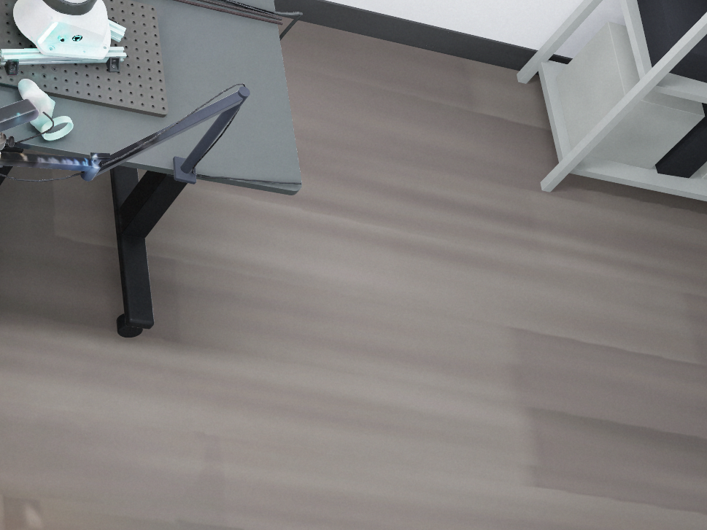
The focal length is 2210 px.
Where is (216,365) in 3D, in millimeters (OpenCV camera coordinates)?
(-345, 253, 5562)

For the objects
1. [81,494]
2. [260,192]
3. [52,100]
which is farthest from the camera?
[260,192]

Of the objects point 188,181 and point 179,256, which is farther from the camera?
point 179,256

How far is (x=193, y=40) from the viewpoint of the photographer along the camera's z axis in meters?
5.076

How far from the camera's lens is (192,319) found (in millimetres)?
5604

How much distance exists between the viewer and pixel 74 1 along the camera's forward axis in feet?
15.426

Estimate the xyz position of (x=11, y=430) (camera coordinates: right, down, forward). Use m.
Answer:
(-0.798, 0.386, 5.164)

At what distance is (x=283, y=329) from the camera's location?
5.733m

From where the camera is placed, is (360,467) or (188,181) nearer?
(188,181)

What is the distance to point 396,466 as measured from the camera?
18.611ft

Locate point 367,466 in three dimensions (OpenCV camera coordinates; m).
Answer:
(0.035, 0.512, 5.626)

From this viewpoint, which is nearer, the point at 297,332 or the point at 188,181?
the point at 188,181

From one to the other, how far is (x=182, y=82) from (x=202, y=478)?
0.999 meters

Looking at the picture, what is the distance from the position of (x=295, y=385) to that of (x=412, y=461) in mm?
366

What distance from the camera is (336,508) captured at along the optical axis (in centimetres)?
550.6

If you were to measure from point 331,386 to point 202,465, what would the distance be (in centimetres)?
48.8

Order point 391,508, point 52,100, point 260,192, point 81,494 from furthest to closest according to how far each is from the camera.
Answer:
point 260,192 → point 391,508 → point 81,494 → point 52,100

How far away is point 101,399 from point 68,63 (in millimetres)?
917

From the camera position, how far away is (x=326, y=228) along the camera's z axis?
599.9 cm

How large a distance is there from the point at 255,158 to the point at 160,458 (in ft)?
2.711

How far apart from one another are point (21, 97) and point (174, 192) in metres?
0.713

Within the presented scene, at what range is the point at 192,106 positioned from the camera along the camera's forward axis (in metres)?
4.966

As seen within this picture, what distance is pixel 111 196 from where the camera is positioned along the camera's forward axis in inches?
224.04
